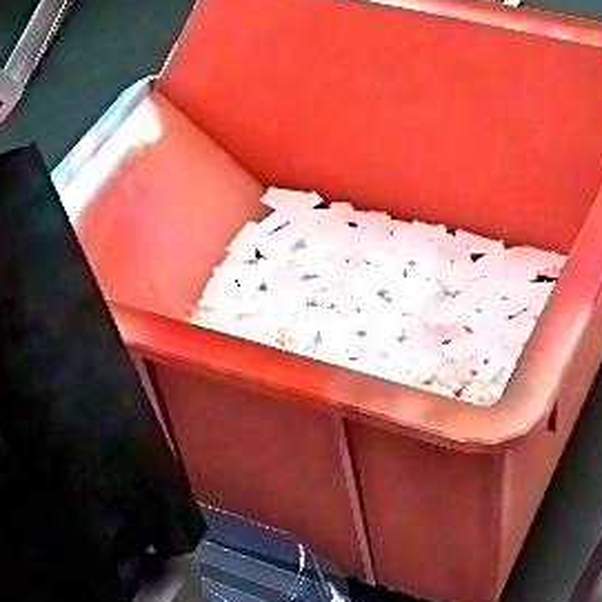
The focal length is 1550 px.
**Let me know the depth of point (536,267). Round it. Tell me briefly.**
Estimated at 41 cm.

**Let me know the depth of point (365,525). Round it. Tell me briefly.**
Estimated at 34 cm.

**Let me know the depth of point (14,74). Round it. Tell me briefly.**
Estimated at 51 cm.

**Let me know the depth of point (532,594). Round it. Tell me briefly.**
Estimated at 36 cm.

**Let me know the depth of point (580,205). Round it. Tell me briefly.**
Estimated at 40 cm.

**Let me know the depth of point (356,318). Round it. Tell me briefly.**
Estimated at 41 cm.

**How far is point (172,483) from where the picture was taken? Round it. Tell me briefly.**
Approximately 22 cm.

